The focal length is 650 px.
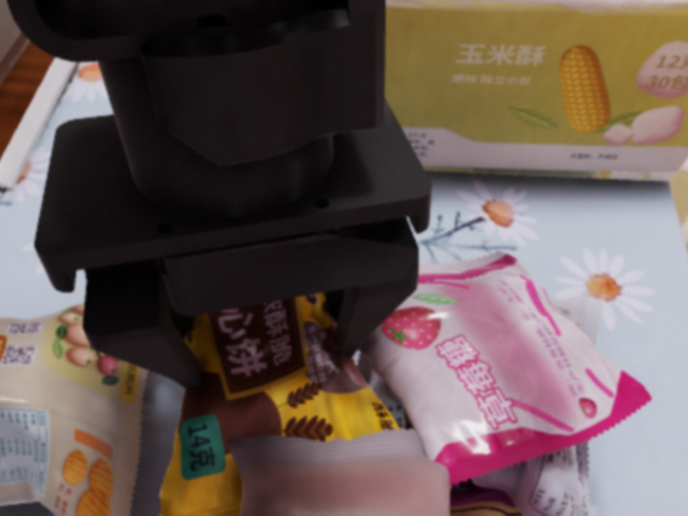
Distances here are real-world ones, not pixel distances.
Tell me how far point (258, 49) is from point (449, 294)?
0.14m

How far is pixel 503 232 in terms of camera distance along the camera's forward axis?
1.237ft

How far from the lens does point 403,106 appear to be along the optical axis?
1.167 ft

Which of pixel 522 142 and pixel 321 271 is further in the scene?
pixel 522 142

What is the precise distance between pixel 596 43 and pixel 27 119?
34.4 centimetres

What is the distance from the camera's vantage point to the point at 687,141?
368mm

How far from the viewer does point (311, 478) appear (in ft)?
0.68

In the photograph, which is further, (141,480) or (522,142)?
(522,142)

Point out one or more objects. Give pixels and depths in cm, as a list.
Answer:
- pink strawberry candy bag (493, 306): 24.4 cm

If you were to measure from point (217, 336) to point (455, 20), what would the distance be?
0.19 m

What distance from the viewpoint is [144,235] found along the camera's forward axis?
6.49 inches

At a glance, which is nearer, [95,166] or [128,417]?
[95,166]

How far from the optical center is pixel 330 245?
181 mm

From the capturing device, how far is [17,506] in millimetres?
288

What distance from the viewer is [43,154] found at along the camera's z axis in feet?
1.38

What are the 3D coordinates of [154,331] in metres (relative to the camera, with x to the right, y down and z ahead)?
(-0.052, 0.020, 0.182)

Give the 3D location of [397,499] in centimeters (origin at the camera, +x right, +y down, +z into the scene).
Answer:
(1.7, 7.5, 20.2)

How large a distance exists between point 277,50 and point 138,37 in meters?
0.03
